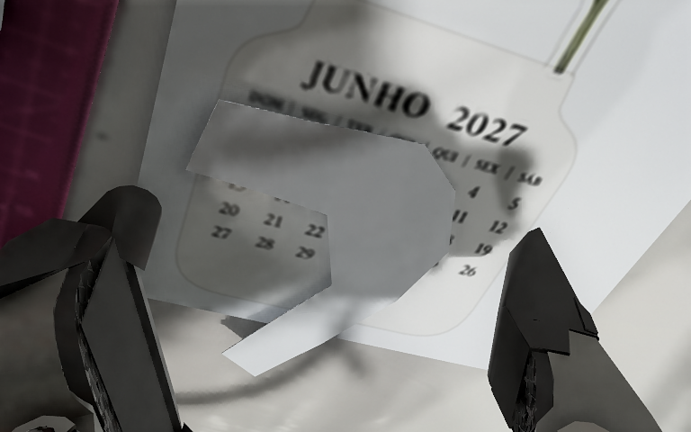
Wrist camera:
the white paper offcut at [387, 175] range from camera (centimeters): 13
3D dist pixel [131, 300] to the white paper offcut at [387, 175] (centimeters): 6
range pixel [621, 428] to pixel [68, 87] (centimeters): 11
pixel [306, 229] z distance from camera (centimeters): 14
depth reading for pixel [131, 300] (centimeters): 10
